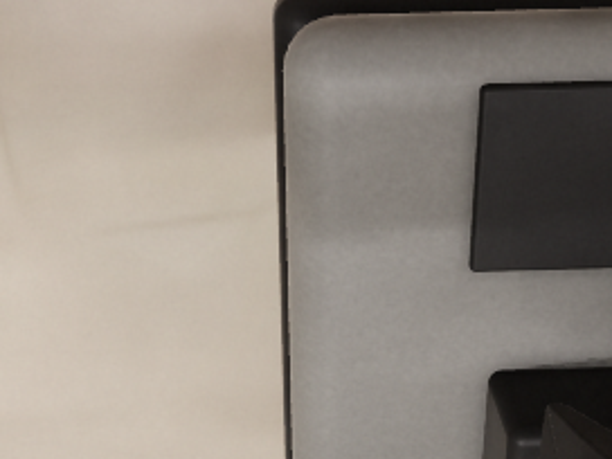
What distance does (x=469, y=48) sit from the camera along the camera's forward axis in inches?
26.94

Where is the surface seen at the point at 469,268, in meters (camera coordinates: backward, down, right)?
(-0.753, 0.030, 0.125)

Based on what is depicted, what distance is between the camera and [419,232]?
738 mm

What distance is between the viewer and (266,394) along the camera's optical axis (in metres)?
1.039

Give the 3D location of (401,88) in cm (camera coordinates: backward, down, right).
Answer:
(-68.6, -10.0, 6.7)

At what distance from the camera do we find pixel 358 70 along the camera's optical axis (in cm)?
68.1

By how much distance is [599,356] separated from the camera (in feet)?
2.605

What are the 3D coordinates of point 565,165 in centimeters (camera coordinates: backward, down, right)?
(-70.9, -4.7, 18.8)

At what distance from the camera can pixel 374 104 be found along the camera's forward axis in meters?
0.690

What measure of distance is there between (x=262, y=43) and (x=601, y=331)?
14.90 inches

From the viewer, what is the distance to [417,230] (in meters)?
0.737

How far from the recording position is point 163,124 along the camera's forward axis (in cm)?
89.8

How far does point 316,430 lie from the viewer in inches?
32.44
